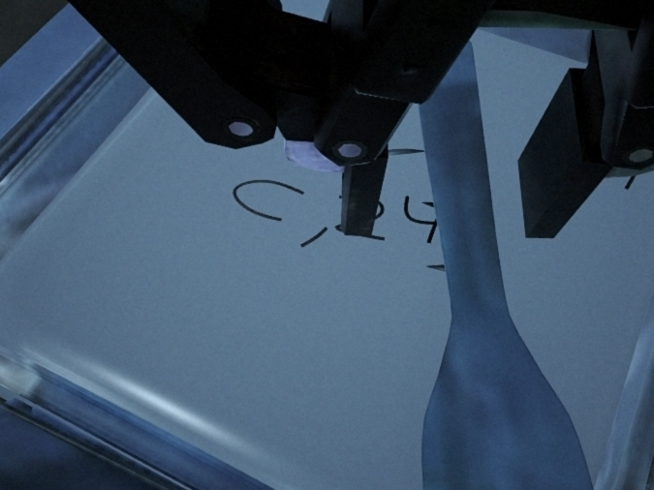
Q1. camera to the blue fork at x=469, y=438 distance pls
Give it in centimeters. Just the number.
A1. 13.8

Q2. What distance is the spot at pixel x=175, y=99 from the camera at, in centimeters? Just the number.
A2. 11.1

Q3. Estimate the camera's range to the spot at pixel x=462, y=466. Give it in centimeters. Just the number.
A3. 13.5

